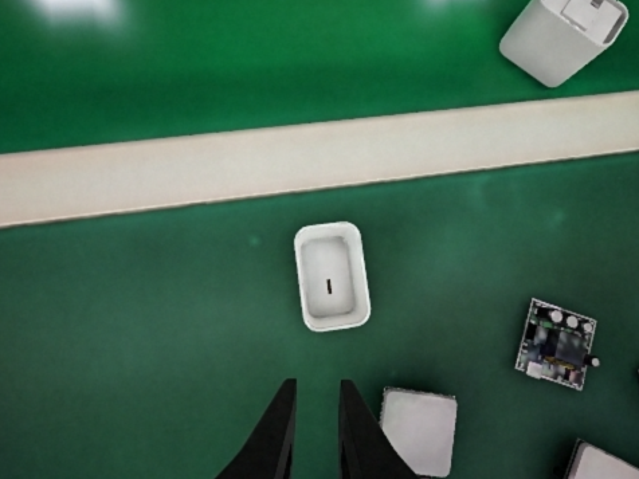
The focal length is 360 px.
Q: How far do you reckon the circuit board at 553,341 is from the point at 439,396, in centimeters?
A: Measured in 3D, the distance from the circuit board at 553,341 to the point at 439,396 is 6.8 cm.
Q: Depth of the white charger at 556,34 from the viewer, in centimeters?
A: From where the picture was taken, the white charger at 556,34 is about 18.1 cm away.
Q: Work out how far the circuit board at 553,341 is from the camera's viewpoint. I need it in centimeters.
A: The circuit board at 553,341 appears at a camera distance of 18.4 cm.
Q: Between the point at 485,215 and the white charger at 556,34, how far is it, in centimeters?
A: The 3D distance between the white charger at 556,34 and the point at 485,215 comes to 10.1 cm.
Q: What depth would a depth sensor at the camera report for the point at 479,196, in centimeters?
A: The z-distance from the camera to the point at 479,196 is 20.6 cm.
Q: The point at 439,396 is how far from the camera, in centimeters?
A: The distance from the camera to the point at 439,396 comes out to 17.6 cm.
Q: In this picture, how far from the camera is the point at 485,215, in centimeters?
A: In camera coordinates, the point at 485,215 has a depth of 20.5 cm.
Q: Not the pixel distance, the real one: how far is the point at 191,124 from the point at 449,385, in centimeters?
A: The segment joining the point at 191,124 and the point at 449,385 has a length of 20.1 cm.
